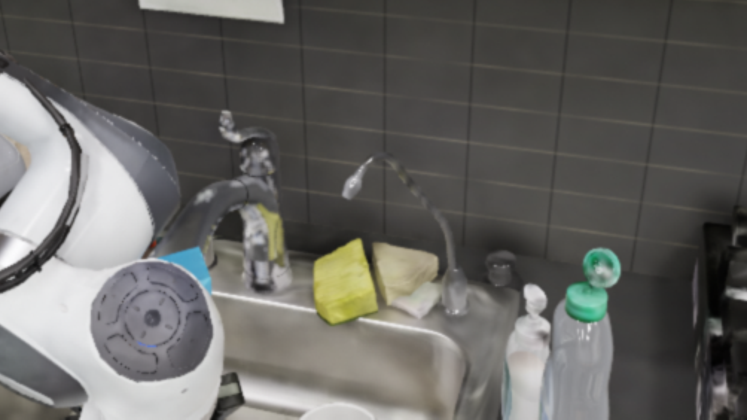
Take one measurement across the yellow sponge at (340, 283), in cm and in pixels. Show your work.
Physical size ~ 6.3 cm
Endpoints: (314, 291), (370, 275)
Apparent size = sqrt((370 - 314)**2 + (291 - 275)**2) = 58 px
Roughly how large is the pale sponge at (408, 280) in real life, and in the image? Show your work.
Physical size ~ 6.4 cm
Endpoints: (376, 280), (431, 280)
Apparent size = 431 - 376 = 55 px
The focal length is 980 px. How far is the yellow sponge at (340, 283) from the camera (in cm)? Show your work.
Distance from the camera = focal length * physical size / apparent size = 980 * 6.3 / 58 = 106.4 cm
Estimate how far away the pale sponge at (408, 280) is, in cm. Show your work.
Distance from the camera = focal length * physical size / apparent size = 980 * 6.4 / 55 = 114.0 cm
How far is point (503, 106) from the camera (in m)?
1.069
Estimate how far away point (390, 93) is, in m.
1.101
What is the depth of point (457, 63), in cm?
106.0
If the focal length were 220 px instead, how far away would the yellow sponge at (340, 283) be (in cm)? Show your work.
Distance from the camera = focal length * physical size / apparent size = 220 * 6.3 / 58 = 23.9 cm
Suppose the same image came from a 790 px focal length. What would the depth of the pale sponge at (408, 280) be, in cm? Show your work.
Distance from the camera = focal length * physical size / apparent size = 790 * 6.4 / 55 = 91.9 cm
